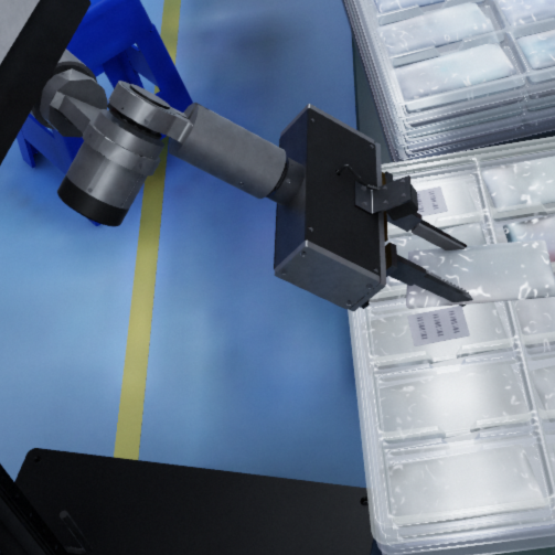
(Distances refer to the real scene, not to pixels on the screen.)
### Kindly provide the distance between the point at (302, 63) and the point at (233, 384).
903 millimetres

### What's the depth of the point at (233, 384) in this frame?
1889 millimetres

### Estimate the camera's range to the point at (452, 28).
1164 millimetres

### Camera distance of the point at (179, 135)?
779 millimetres

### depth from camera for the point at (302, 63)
2451 millimetres

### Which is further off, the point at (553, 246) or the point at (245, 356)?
the point at (245, 356)

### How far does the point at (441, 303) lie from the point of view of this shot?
894 millimetres

